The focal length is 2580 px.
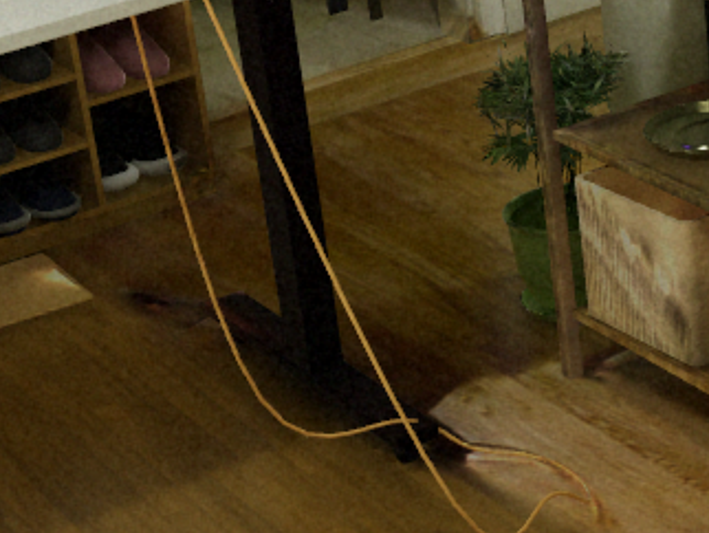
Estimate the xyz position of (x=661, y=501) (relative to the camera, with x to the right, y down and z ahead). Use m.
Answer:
(0.440, 0.336, 3.694)

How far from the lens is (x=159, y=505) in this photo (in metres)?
3.88

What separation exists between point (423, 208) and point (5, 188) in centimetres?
82.6

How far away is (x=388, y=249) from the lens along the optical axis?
183.09 inches

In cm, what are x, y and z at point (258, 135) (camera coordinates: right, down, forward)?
(-14.7, -20.1, 395.4)

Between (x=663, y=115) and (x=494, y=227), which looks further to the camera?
(x=494, y=227)

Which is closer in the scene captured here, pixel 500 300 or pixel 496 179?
pixel 500 300

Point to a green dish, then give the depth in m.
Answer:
(672, 128), 3.849 m

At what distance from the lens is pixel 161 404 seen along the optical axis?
419.6cm

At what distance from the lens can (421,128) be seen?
518.8cm

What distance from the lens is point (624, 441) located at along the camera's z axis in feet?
12.70

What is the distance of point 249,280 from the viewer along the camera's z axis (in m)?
4.61

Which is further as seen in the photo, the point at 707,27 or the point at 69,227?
the point at 69,227

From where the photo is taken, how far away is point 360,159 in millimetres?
5077

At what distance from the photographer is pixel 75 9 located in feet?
11.04

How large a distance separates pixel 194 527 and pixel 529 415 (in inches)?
22.07

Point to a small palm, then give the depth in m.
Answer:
(518, 89), 4.096 m

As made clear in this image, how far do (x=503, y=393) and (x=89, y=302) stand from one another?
0.90 m

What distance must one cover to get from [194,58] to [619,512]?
5.158 feet
